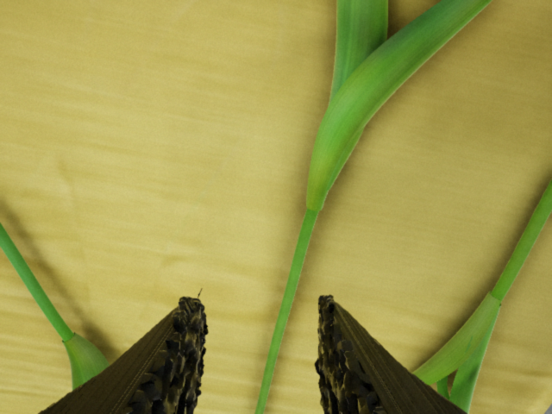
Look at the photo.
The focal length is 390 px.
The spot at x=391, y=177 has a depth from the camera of 159 millimeters.
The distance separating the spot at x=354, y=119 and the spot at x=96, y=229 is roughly 122 millimeters.
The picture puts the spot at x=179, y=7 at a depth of 134 millimeters.
